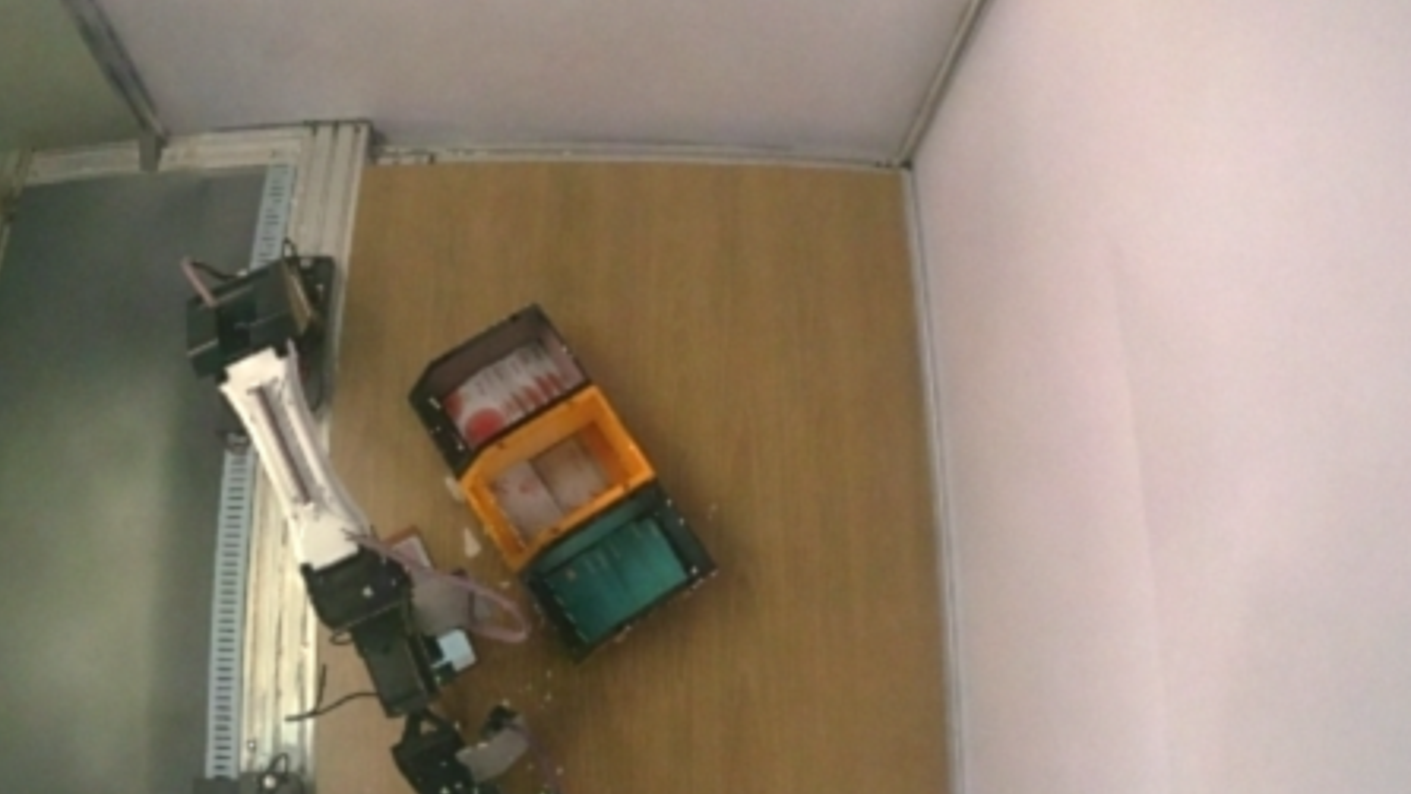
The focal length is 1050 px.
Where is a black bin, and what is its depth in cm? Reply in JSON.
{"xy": [650, 491], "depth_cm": 111.6}
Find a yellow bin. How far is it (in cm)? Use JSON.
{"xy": [583, 406], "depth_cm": 113.4}
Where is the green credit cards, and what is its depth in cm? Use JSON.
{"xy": [624, 552], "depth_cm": 115.6}
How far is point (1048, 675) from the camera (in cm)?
94.0
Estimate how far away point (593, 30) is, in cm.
111.9
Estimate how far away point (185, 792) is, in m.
1.04
